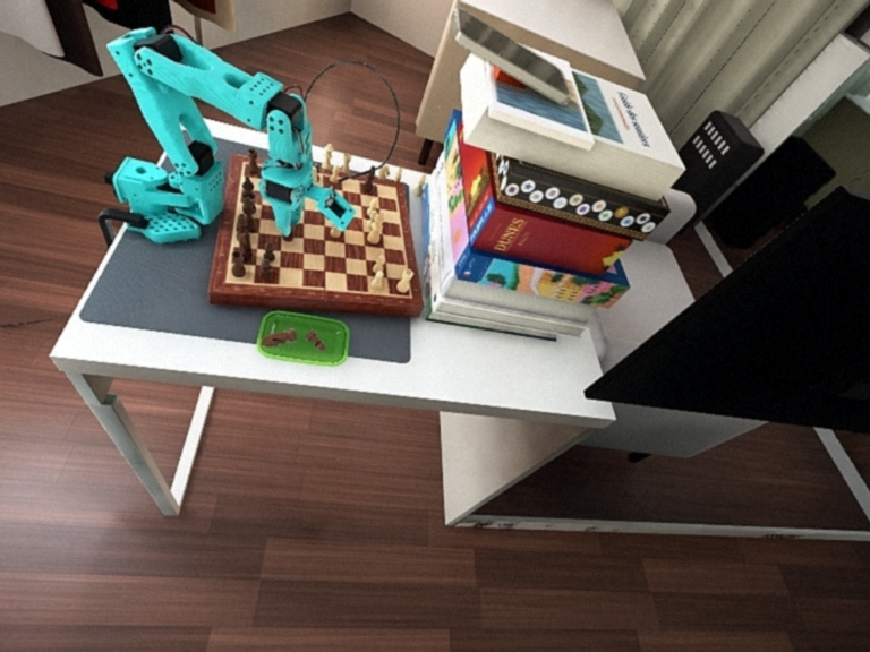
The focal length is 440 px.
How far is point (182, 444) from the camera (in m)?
1.15
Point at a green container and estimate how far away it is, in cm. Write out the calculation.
Location: (330, 335)
Opposite edges: (259, 332), (348, 345)
Size in pixels = sqrt((348 - 259)**2 + (345 - 332)**2) = 90 px
Physical size ~ 11.3 cm
Depth = focal length * physical size / size in pixels = 440 * 11.3 / 90 = 55.2 cm
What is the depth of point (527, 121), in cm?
41.5
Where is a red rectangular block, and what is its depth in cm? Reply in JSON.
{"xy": [492, 225], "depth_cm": 51.9}
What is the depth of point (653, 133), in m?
0.51
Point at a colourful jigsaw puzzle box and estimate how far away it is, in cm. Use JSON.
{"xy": [574, 290], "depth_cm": 60.2}
